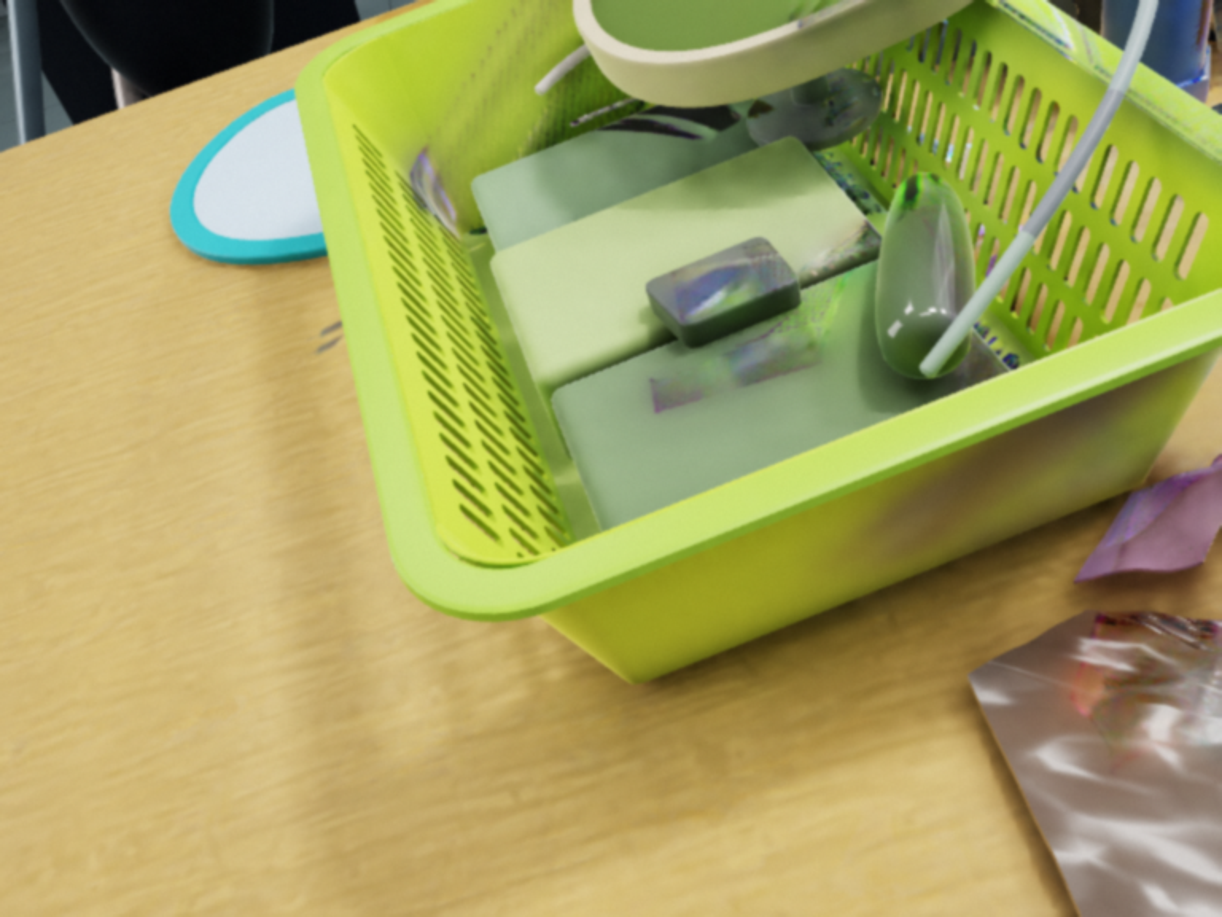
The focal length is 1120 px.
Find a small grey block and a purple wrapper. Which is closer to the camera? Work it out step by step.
Small grey block: pixel (756, 287), depth ≈ 28.8 cm
Purple wrapper: pixel (1170, 527), depth ≈ 25.2 cm
Depths: 25.2 < 28.8
Answer: purple wrapper
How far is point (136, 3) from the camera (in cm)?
121.7
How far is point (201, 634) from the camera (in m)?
0.324
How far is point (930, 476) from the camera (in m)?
0.233
